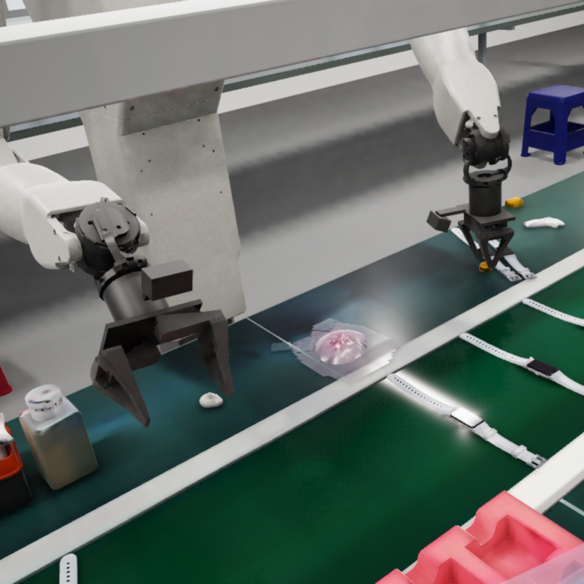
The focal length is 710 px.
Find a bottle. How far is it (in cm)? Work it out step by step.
Location: (63, 462)
Opposite edges: (32, 452), (87, 431)
Size in the image = sqrt((87 - 32)**2 + (452 - 431)**2) = 59 px
Physical size ~ 7.3 cm
Distance from the camera = focal length * physical size / size in the image = 710 * 7.3 / 59 = 87.8 cm
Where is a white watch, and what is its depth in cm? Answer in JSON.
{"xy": [493, 439], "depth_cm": 89.0}
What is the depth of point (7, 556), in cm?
78.8
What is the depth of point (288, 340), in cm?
115.6
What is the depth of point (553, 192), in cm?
165.4
